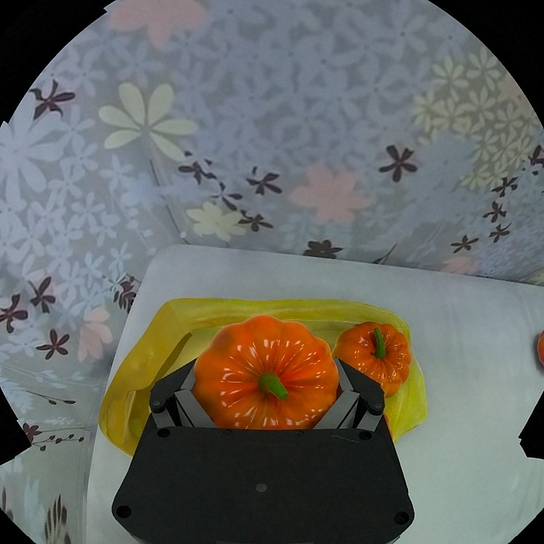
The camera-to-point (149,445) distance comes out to 60 millimeters.
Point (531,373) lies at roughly 219 millimeters from the camera.
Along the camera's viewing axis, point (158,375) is 246 millimeters out.
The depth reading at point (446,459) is 179 millimeters.
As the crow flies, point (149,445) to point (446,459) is 317 millimeters.
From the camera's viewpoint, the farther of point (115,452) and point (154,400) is point (115,452).
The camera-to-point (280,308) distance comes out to 231 millimeters.
